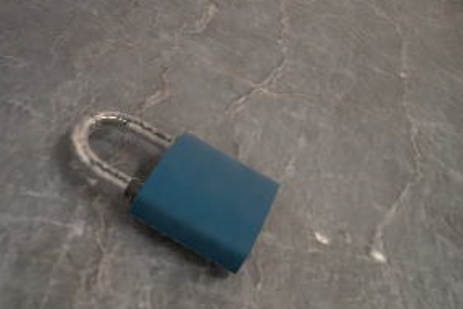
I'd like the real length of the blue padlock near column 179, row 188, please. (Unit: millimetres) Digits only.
61

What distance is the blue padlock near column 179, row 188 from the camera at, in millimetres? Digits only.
176

